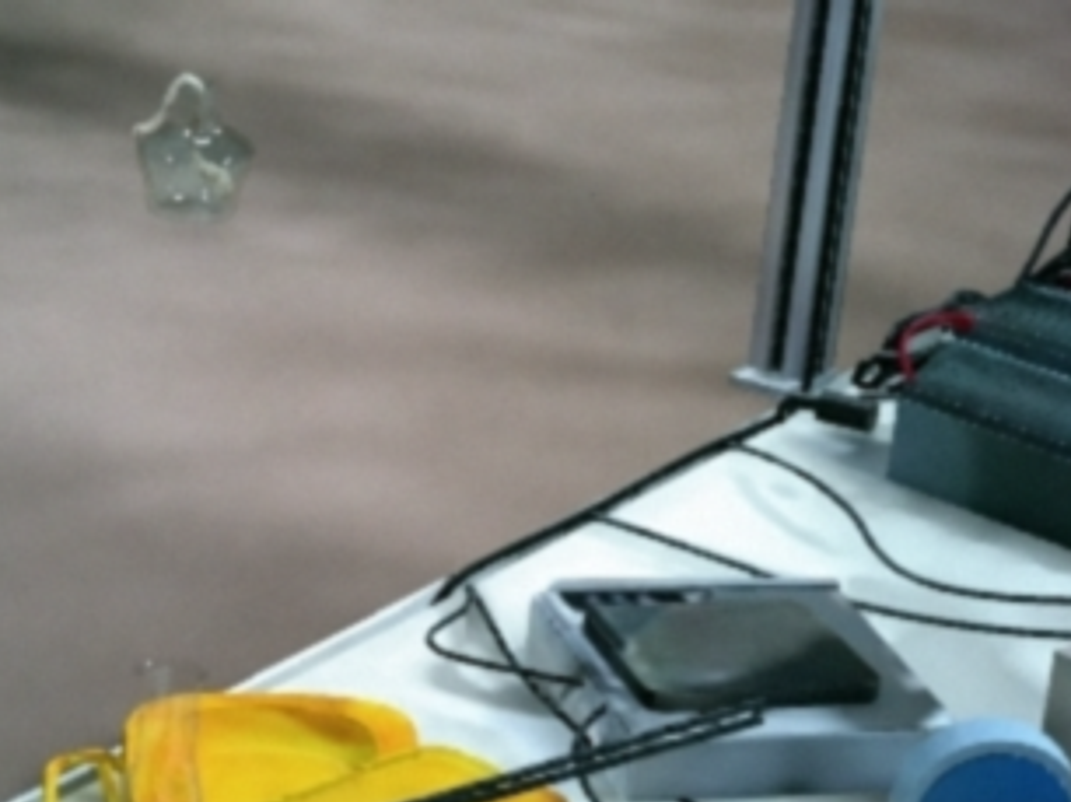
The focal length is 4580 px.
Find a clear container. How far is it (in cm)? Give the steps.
Location: (176, 180)
Endpoints: (179, 77), (210, 223)
Apparent size = sqrt((210 - 179)^2 + (223 - 77)^2) = 149 px
Physical size: about 9.8 cm
Depth = focal length * physical size / apparent size = 4580 * 9.8 / 149 = 301.2 cm
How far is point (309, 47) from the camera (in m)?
3.429
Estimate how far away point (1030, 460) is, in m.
2.622
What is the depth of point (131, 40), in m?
3.408
